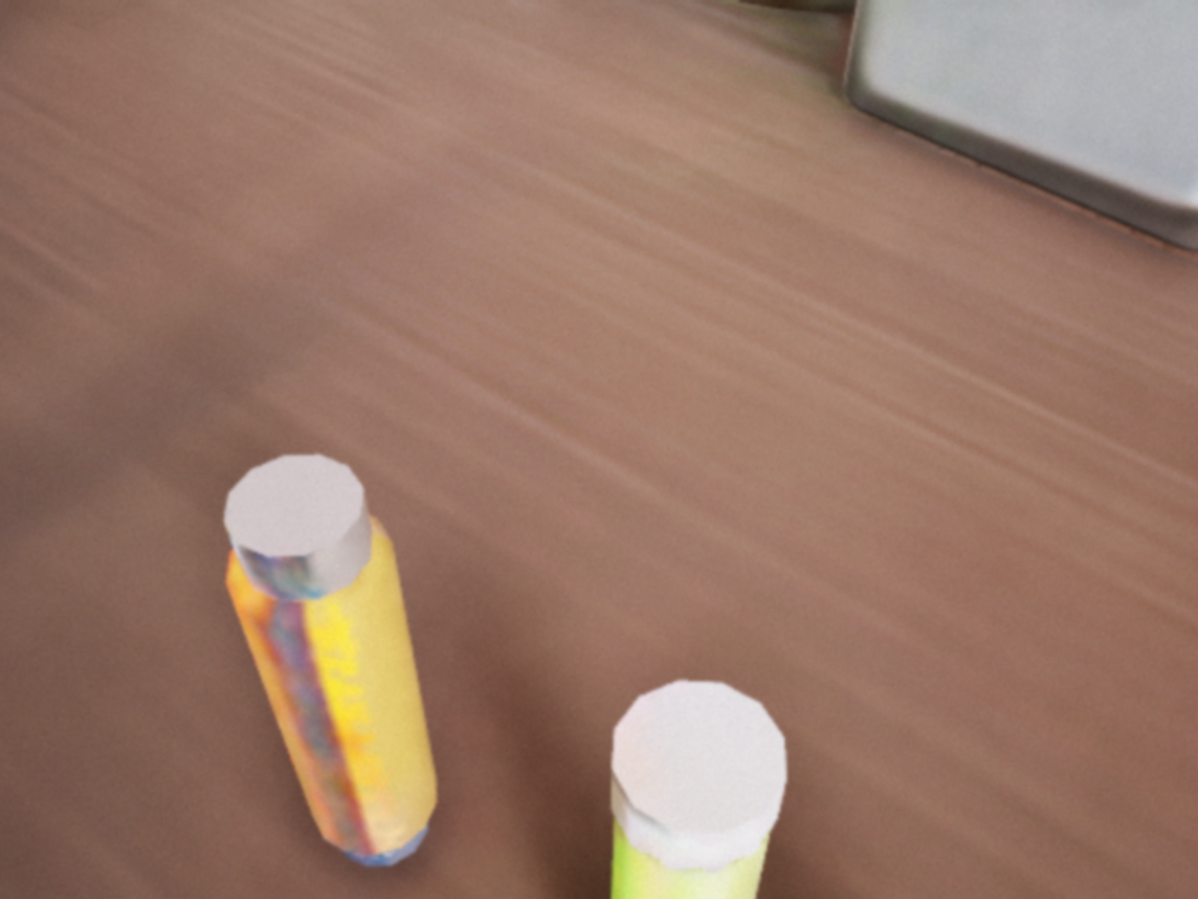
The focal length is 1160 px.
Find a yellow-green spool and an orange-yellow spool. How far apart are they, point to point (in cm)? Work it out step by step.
Yellow-green spool: pixel (715, 755), depth ≈ 9.0 cm
Orange-yellow spool: pixel (330, 576), depth ≈ 10.2 cm
Offset in the image plane ≈ 3.6 cm
Depth offset = 10.2 - 9.0 = 1.2 cm
Distance = sqrt(offset in the image plane^2 + depth offset^2) = sqrt(3.6^2 + 1.2^2) = 3.8 cm
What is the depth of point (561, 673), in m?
0.166
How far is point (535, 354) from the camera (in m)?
0.211
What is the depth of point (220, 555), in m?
0.177
